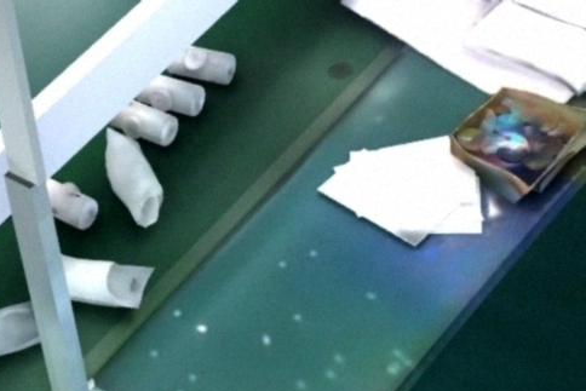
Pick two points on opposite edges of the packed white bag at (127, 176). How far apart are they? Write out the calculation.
Real size ≈ 6.1 cm
Opposite edges: (111, 186), (149, 165)
Size in the image = √((149 − 111)² + (186 − 165)²) = 43 px
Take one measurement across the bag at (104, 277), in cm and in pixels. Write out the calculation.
Real size ≈ 5.8 cm
Opposite edges: (101, 304), (107, 261)
Size in the image = √((107 − 101)² + (304 − 261)²) = 43 px
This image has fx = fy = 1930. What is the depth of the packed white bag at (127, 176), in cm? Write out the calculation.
Distance from the camera = focal length × real size ÷ size in the image = 1930 × 6.1 ÷ 43 = 273.8 cm
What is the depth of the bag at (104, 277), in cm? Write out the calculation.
Distance from the camera = focal length × real size ÷ size in the image = 1930 × 5.8 ÷ 43 = 260.3 cm
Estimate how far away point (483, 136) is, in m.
2.636
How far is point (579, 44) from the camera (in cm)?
275.3
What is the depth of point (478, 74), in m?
2.767
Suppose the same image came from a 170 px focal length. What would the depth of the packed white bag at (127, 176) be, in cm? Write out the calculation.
Distance from the camera = focal length × real size ÷ size in the image = 170 × 6.1 ÷ 43 = 24.1 cm
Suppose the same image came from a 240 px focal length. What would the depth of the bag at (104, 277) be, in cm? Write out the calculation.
Distance from the camera = focal length × real size ÷ size in the image = 240 × 5.8 ÷ 43 = 32.4 cm
